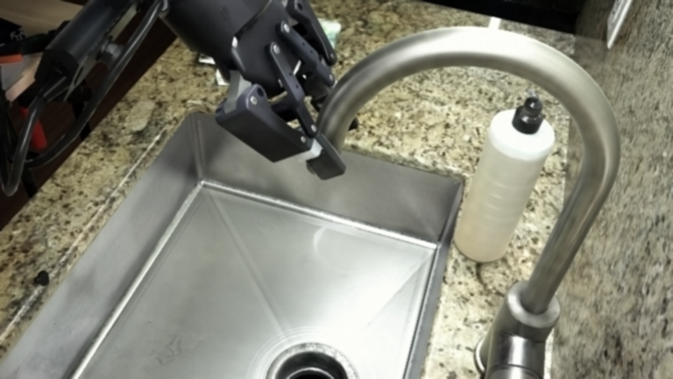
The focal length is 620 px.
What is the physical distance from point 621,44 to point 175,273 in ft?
2.06

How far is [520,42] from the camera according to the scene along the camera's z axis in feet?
1.19

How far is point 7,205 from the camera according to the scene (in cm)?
181.8

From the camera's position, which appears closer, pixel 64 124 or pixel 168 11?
pixel 168 11

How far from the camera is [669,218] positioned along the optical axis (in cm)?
41.2

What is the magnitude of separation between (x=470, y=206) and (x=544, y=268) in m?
0.17

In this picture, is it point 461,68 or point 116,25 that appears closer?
point 116,25

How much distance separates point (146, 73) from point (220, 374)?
43.7 centimetres

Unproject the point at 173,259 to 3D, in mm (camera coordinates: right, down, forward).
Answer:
(-228, 98, 868)

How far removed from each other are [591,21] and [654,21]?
36.0 centimetres

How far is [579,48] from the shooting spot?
0.96m

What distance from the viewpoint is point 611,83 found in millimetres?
687

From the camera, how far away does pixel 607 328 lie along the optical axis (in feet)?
1.56

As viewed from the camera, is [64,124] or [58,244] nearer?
[58,244]

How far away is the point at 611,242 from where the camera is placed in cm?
52.8

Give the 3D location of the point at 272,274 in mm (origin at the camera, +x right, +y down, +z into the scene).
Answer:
(-89, 118, 865)

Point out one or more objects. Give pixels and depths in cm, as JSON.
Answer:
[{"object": "white soap bottle", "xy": [517, 151], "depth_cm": 57.3}, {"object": "faucet spout", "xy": [350, 101], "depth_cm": 40.4}]

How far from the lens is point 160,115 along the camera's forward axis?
83.4 cm
